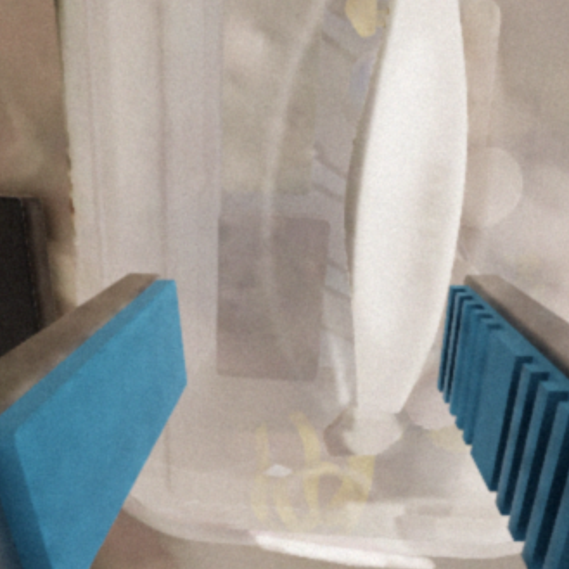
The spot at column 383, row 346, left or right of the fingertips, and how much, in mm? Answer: I'd say 21 millimetres right.
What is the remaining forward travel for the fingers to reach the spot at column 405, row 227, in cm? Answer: 5.0 centimetres forward.
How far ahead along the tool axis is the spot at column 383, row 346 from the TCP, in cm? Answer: 4.8 centimetres forward.
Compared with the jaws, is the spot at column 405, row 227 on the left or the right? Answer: The spot at column 405, row 227? right.
